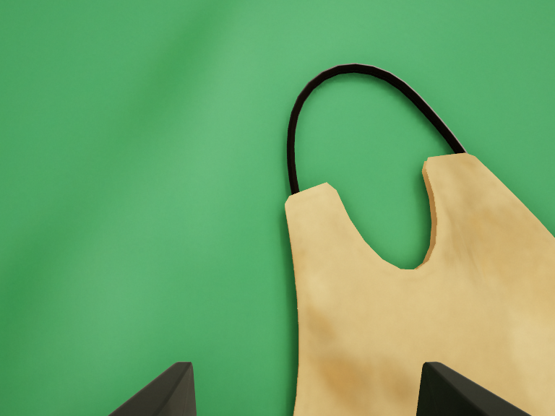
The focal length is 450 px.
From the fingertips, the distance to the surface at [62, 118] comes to 11.8 cm.
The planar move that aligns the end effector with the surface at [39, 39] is 8.7 cm left and 6.2 cm up.
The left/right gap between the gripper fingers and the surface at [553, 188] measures 8.2 cm right.
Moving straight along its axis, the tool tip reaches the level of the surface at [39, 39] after 9.9 cm.
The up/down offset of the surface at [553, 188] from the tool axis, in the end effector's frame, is 1.7 cm up.
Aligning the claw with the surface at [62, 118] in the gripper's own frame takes 7.6 cm left and 3.7 cm up.
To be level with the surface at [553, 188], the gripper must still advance 7.0 cm.
